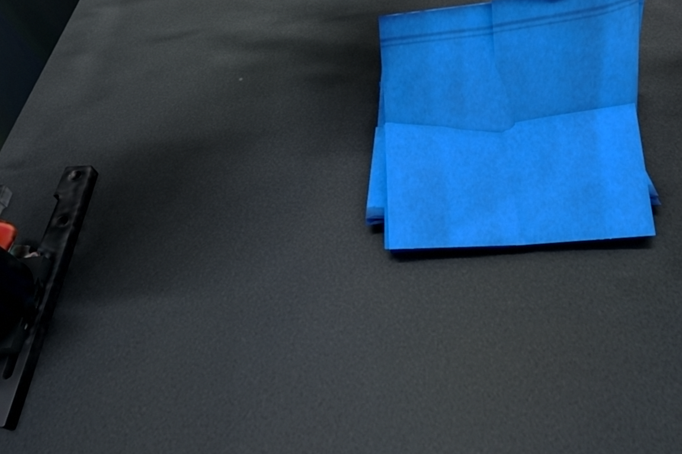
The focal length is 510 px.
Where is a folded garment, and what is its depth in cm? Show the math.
Position in the image: (524, 83)
Opposite edges: (379, 107), (637, 93)
Apparent size = √((637 − 379)² + (107 − 93)²) = 258 px
True size ≈ 15.9 cm
Distance from the camera = focal length × true size ÷ apparent size = 510 × 15.9 ÷ 258 = 31.4 cm
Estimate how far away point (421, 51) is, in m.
0.325
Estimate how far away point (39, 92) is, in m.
0.491
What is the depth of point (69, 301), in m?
0.350
